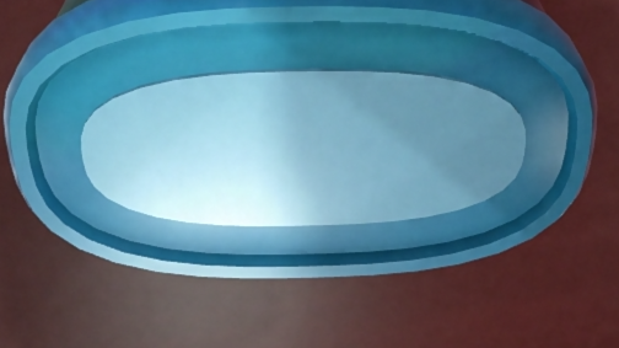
dist the surface at <176, 278> to the blue container at <383, 52>? [inches] Reply in plain English. Taking depth into account, the surface at <176, 278> and the blue container at <383, 52> are 4.4 inches apart.
camera to the blue container at <383, 52> distance pls
[inches] Reply in plain English. The estimated depth of the blue container at <383, 52> from the camera is 2.6 inches.
Given 3.6 inches, is the surface at <176, 278> nearer the camera than that? Yes or no? no
Which sits in front relative to the camera, the surface at <499, 62> or the surface at <195, 294>? Reply in plain English. Weighing the surface at <499, 62> against the surface at <195, 294> for camera distance, the nearer is the surface at <499, 62>.
